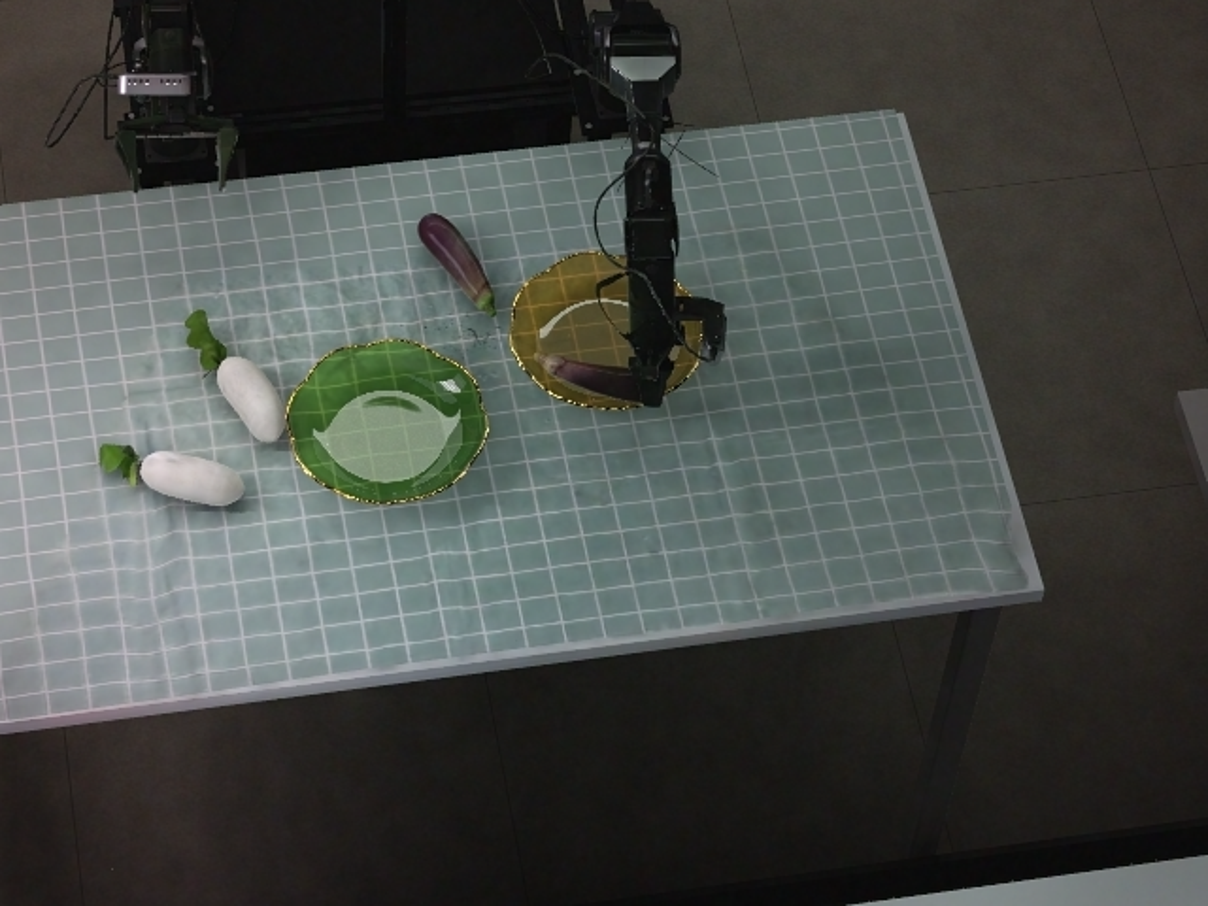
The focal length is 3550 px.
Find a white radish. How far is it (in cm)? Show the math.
Position in the image: (168, 469)
Edge pixels: (100, 455), (243, 491)
Apparent size = √((243 - 100)² + (491 - 455)²) = 147 px
Real size ≈ 18.7 cm
Depth = focal length × real size / apparent size = 3550 × 18.7 / 147 = 451.6 cm
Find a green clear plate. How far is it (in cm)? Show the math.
Position in the image: (429, 421)
Edge pixels: (290, 438), (483, 406)
Apparent size = √((483 - 290)² + (438 - 406)²) = 196 px
Real size ≈ 24.1 cm
Depth = focal length × real size / apparent size = 3550 × 24.1 / 196 = 436.5 cm
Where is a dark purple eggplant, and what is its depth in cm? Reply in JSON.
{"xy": [627, 387], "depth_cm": 434.4}
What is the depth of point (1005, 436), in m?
5.372
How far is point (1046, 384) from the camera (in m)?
5.433
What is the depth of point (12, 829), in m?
4.907
